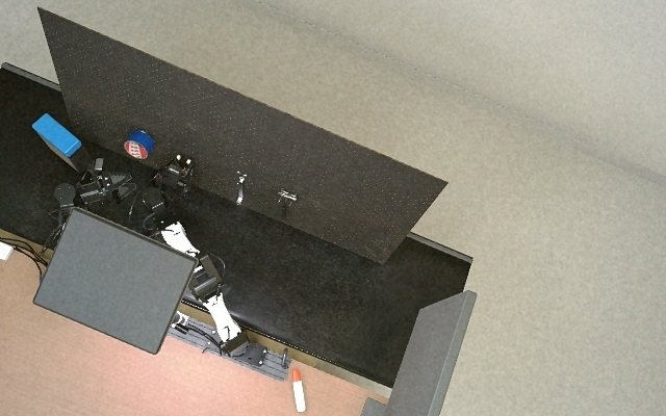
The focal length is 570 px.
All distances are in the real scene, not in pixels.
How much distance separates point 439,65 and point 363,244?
141.4 cm

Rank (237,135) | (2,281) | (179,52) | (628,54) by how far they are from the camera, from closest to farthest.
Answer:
(237,135) < (2,281) < (628,54) < (179,52)

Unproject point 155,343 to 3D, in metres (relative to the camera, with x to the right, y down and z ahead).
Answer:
(-0.302, 0.232, 0.979)

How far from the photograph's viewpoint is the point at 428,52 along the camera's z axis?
2981 millimetres

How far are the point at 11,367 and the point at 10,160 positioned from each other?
2.322 ft

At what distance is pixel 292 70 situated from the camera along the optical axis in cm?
313.6

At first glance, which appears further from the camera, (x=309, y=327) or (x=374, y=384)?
(x=374, y=384)

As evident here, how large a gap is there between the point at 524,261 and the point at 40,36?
9.122 feet

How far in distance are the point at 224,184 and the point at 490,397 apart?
1.711m

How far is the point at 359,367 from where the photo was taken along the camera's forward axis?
1998mm

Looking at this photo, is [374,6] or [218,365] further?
[374,6]

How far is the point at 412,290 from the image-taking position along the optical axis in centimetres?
210.6

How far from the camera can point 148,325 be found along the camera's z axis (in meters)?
0.978

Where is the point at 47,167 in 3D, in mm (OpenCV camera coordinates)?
(-1009, -142, 2028)

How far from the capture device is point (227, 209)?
2.086 metres

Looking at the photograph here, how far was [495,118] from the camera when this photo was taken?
324.8 centimetres

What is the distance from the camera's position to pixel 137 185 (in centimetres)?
206.0

